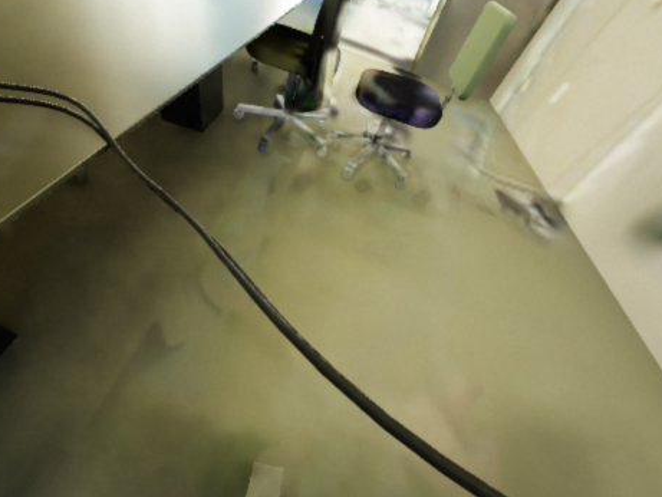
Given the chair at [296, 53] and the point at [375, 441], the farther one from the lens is the chair at [296, 53].
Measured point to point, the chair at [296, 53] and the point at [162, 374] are 138.2 centimeters apart.
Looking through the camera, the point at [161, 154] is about 127.1 centimeters away.
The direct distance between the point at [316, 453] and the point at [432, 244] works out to 104.3 centimeters.
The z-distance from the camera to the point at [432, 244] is 140.5 centimeters.
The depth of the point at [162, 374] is 75.2 centimeters.
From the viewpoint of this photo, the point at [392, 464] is 77.7 centimeters away.
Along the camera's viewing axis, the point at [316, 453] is 74.3 centimeters out.
